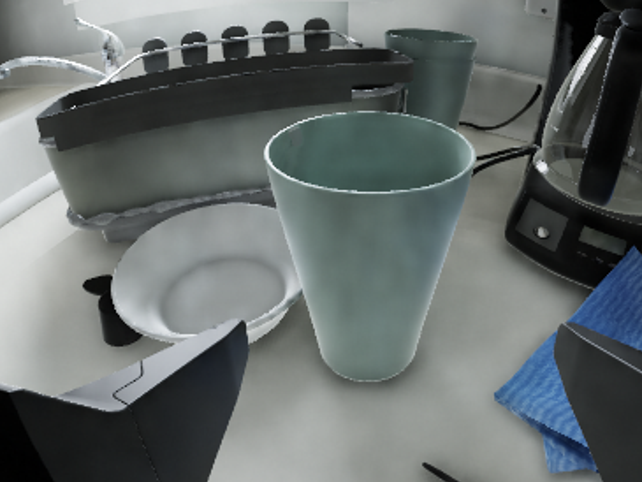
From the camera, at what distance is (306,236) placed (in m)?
0.16

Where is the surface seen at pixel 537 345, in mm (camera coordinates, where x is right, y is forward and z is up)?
(134, 235, -65)

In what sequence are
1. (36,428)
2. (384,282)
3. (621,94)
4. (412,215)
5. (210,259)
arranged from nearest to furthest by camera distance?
(36,428) → (412,215) → (384,282) → (621,94) → (210,259)

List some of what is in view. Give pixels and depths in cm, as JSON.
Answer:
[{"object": "light green cup", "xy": [400, 185], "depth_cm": 22.2}, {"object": "glass coffee carafe", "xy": [612, 160], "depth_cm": 21.0}, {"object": "dish rack", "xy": [310, 80], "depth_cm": 28.6}]

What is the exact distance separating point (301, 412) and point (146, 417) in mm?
162

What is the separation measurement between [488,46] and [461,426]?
0.51m

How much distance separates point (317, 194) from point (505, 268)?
0.695 feet

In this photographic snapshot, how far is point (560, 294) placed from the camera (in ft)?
0.89

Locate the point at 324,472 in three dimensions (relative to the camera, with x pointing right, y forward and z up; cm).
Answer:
(-0.1, 18.3, -11.1)

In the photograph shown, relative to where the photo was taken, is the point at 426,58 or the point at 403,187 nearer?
the point at 403,187

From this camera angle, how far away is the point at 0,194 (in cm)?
83.0

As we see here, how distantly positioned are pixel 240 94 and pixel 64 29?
4.016ft

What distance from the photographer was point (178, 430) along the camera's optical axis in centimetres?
7.3

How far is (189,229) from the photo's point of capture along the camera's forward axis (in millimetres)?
312

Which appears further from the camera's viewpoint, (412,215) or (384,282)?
(384,282)

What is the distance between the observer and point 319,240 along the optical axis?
6.30 inches

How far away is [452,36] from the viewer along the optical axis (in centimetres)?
38.4

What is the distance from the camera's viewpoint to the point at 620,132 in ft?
0.67
